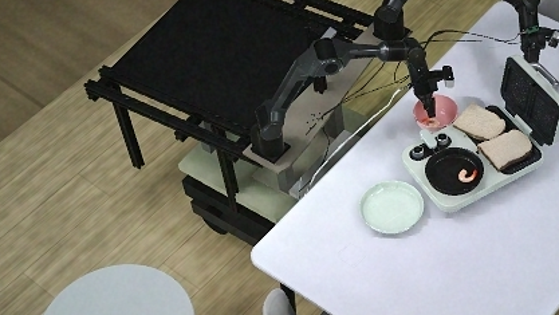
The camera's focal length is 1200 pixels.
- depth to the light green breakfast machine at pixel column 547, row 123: 11 feet
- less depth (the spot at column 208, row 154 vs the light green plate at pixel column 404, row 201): the light green plate at pixel column 404, row 201
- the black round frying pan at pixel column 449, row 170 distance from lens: 11 feet
